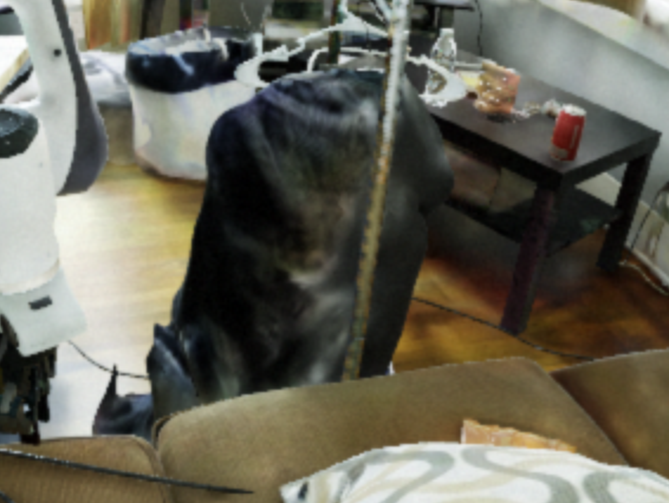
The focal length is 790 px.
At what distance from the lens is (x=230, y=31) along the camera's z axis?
8.167ft

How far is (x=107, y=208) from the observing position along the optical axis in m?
2.24

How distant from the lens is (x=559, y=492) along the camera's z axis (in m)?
0.55

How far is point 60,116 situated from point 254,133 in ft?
1.20

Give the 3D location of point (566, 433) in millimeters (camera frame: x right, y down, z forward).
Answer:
(287, 219, 921)

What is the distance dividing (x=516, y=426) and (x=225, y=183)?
0.49m

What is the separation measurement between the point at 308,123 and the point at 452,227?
1.35 metres

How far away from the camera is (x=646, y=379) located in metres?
1.06

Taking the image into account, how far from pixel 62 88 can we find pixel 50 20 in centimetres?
6.6

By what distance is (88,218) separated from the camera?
7.162ft

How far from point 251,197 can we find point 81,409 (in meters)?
0.74

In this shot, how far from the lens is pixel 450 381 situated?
39.26 inches

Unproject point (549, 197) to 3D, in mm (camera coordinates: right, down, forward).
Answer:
(481, -127, 1717)

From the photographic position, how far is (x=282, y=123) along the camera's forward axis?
1.03 meters

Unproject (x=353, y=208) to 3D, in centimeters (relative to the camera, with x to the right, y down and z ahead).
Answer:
(2.7, -6.2, 113.5)

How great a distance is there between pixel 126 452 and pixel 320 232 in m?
0.41

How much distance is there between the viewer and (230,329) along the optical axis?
45.70 inches

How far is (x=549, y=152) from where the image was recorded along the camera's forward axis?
5.751ft
